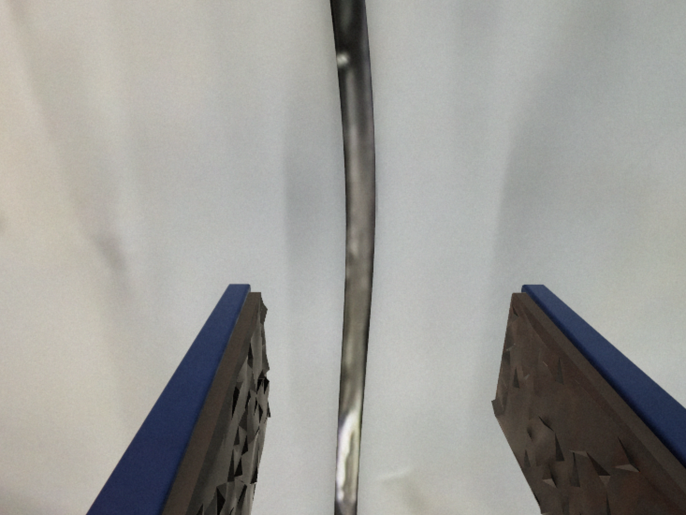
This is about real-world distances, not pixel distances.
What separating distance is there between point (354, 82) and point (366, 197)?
0.024 meters

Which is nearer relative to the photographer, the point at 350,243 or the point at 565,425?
the point at 565,425

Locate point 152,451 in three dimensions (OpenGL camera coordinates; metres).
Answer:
(-0.018, -0.018, -0.043)

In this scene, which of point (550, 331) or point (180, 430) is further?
point (550, 331)

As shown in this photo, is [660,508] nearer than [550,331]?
Yes

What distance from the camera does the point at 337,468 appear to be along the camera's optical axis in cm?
13.4

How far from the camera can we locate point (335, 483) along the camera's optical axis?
0.445 ft

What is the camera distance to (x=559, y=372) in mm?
63

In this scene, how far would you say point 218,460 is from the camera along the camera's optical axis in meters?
0.047

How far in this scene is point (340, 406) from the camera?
126 millimetres

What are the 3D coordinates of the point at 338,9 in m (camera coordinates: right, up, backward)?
(-0.001, 0.048, -0.094)

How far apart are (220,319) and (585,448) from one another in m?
0.050

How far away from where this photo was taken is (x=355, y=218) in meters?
0.108

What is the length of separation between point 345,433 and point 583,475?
0.080 m

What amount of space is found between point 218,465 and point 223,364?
14mm

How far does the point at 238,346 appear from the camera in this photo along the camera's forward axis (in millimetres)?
63

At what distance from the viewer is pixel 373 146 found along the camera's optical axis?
0.338ft
